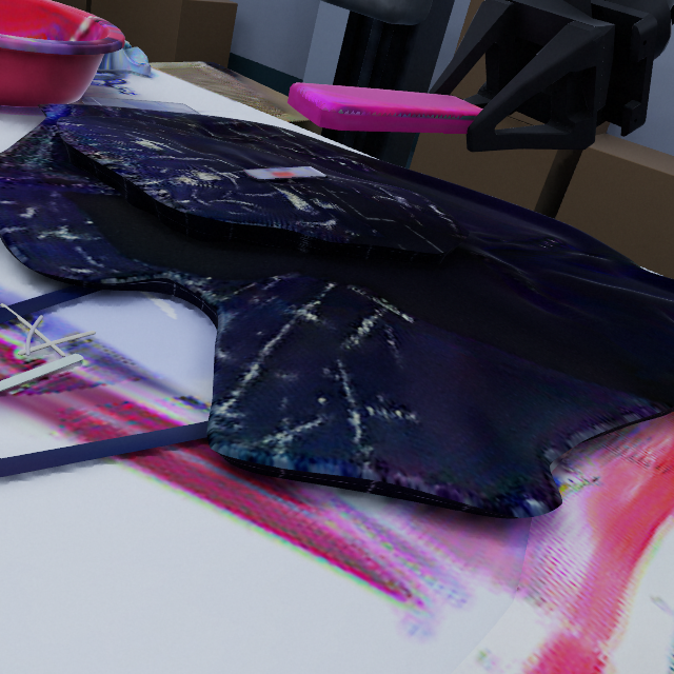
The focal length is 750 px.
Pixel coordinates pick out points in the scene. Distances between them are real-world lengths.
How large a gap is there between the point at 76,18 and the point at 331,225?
14.07 inches

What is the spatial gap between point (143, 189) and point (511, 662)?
27.7cm

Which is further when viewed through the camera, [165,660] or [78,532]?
[78,532]

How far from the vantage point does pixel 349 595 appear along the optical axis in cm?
21.6

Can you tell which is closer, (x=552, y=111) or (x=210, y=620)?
(x=210, y=620)

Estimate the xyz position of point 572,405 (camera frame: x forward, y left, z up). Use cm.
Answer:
(31.8, -10.0, -2.9)

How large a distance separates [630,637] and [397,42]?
85.9 centimetres

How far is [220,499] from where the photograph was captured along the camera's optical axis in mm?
237

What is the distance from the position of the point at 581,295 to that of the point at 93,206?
0.270 meters

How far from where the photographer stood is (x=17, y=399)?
255 mm

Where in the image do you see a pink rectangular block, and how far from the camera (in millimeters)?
(338, 104), 334 millimeters

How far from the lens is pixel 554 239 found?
0.528 m

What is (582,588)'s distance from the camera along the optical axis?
0.793 ft

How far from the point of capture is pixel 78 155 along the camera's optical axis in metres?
0.412

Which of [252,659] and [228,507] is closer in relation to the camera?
[252,659]

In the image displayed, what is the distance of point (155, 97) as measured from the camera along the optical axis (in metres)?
0.633

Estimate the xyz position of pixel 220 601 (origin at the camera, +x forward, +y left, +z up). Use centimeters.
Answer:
(20.4, 3.2, -7.2)

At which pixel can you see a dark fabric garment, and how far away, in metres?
(331, 294), 0.344 metres

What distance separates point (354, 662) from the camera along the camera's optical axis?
197mm
